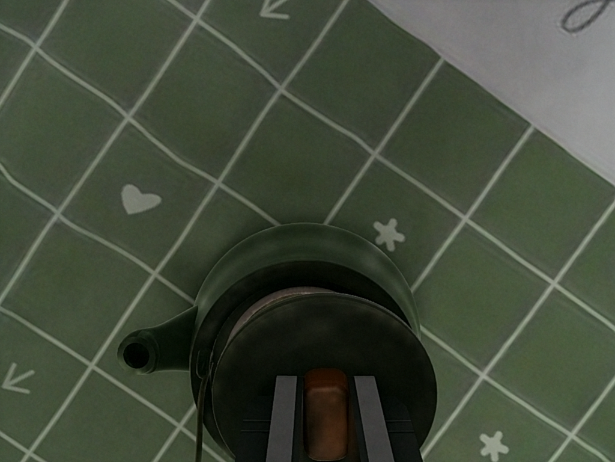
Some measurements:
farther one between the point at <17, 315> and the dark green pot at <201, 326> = point at <17, 315>
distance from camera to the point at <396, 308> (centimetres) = 21.0
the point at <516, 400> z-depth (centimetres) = 27.5
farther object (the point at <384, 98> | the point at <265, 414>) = point at <384, 98>
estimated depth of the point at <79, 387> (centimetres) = 27.4
